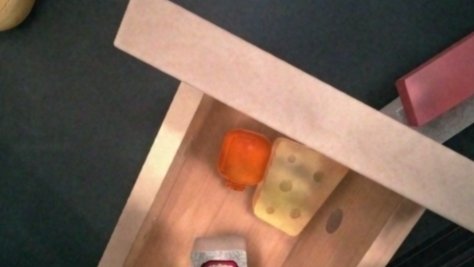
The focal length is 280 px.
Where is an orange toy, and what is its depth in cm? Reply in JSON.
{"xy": [249, 156], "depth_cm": 15.6}
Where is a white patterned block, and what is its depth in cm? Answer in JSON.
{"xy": [225, 255], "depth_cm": 17.7}
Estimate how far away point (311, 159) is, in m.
0.165
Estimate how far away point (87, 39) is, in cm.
19.1
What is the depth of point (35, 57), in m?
0.195
